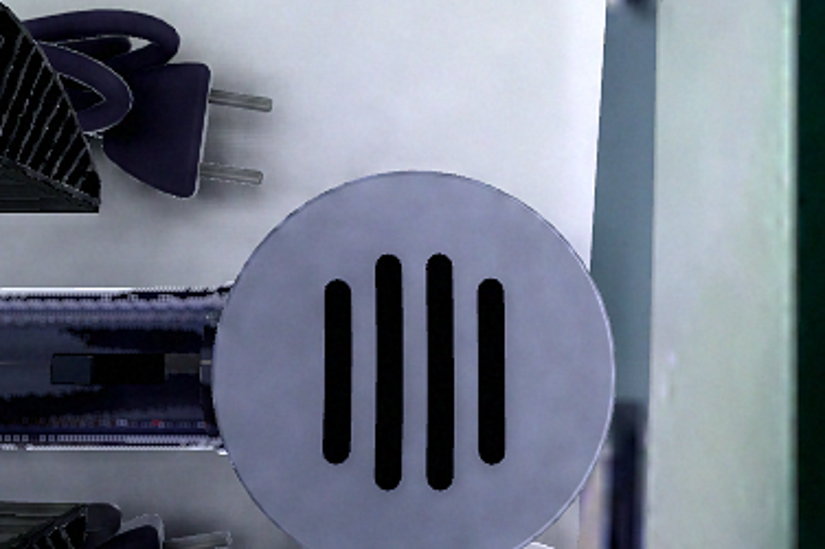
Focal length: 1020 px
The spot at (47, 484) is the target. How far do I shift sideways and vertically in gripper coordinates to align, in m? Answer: 0.030 m left, 0.033 m down.
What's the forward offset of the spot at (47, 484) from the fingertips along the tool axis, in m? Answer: 0.069 m.
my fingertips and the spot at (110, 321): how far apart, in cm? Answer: 1.8 cm.
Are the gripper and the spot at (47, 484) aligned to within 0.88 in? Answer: No.
